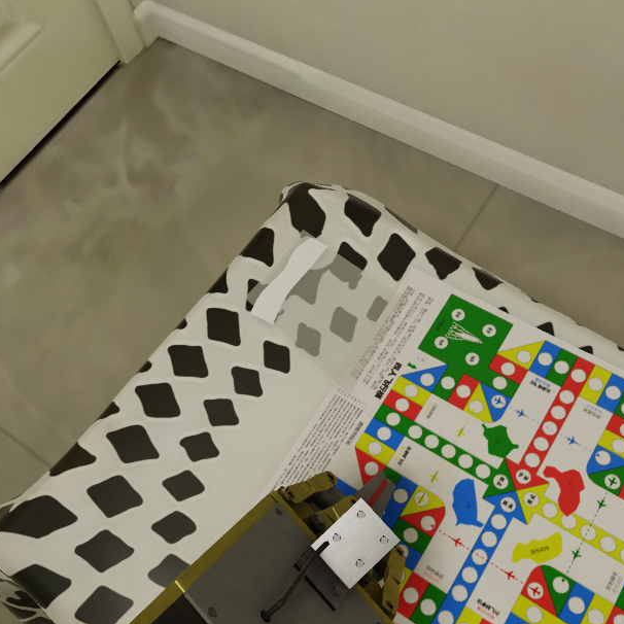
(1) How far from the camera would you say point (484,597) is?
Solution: It's about 476 mm away.
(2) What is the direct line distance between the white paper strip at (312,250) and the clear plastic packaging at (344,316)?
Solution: Straight line: 66 mm.
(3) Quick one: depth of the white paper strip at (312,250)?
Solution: Maybe 602 mm.
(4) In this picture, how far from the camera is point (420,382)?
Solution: Depth: 549 mm.
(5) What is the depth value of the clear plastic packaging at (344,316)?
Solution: Approximately 578 mm.
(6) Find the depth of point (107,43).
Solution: I'd estimate 1427 mm.
